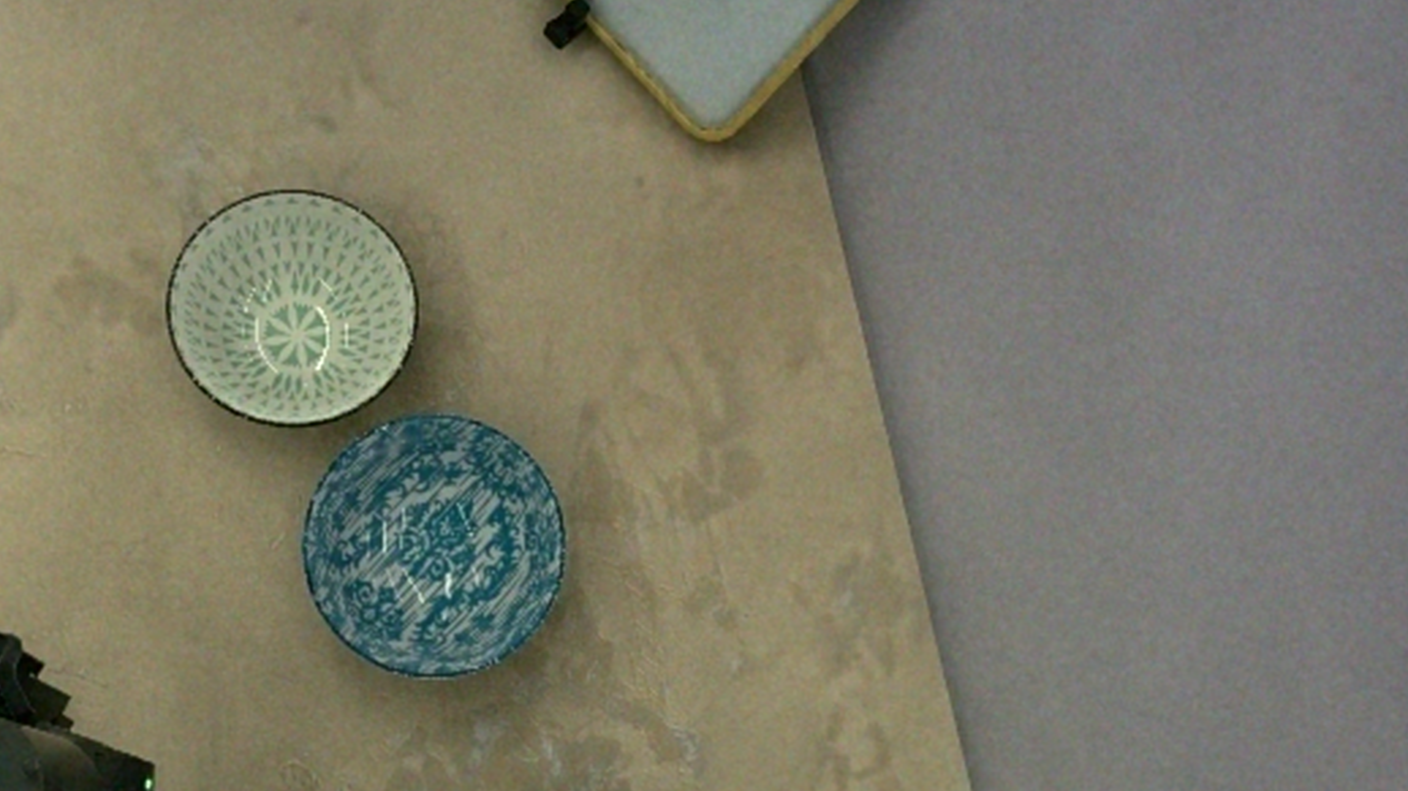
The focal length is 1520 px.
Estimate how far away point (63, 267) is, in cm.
76.9
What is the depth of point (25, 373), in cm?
75.4
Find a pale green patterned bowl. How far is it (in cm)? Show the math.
Location: (270, 286)
Opposite edges: (165, 308), (418, 308)
Size in pixels = 418 - 165 = 253 px
Real size ~ 11.8 cm
Depth = focal length * real size / size in pixels = 1520 * 11.8 / 253 = 70.9 cm
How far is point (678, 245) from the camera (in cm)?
81.8
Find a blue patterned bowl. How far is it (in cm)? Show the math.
Location: (430, 512)
Opposite edges: (315, 605), (551, 488)
Size in pixels = sqrt((551 - 315)**2 + (605 - 488)**2) = 263 px
Real size ~ 11.9 cm
Depth = focal length * real size / size in pixels = 1520 * 11.9 / 263 = 68.8 cm
